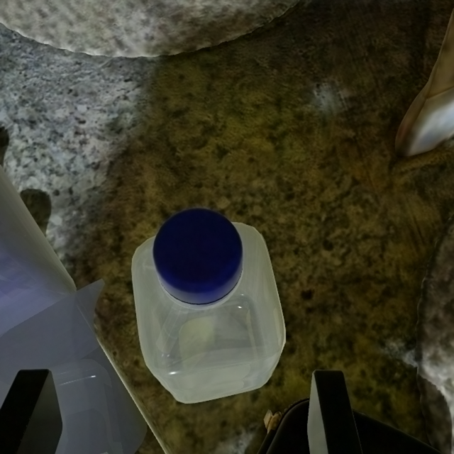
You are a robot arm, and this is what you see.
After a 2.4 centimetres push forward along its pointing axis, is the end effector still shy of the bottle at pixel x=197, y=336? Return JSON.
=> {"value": true}
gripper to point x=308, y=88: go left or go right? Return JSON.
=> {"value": "right"}
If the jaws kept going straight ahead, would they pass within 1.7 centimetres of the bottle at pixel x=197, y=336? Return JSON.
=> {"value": false}
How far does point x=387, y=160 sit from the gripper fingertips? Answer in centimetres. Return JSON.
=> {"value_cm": 30.4}
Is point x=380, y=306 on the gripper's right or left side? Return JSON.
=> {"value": "right"}
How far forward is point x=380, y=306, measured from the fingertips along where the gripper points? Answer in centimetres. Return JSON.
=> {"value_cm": 18.6}
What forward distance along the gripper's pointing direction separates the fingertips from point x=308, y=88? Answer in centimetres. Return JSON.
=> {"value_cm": 32.3}
